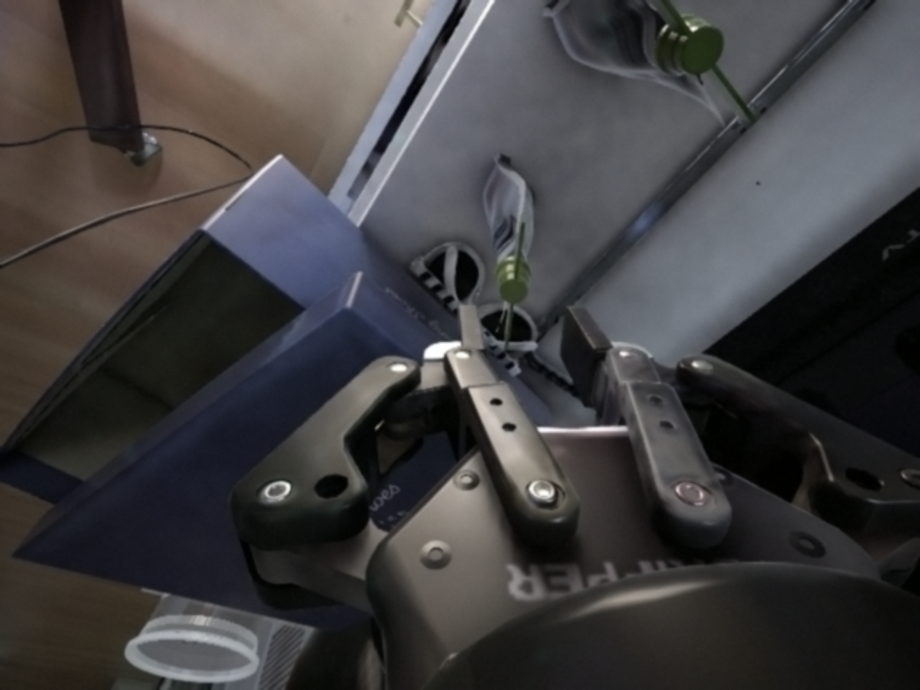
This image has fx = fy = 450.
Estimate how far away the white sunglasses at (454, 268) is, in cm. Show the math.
True size ≈ 4.0 cm
Opposite edges: (432, 291), (472, 251)
Apparent size = √((472 - 432)² + (291 - 251)²) = 57 px
Distance from the camera = focal length · true size / apparent size = 450 · 4.0 / 57 = 31.6 cm
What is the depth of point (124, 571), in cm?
31.8
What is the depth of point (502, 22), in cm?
24.2
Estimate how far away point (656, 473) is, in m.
0.079
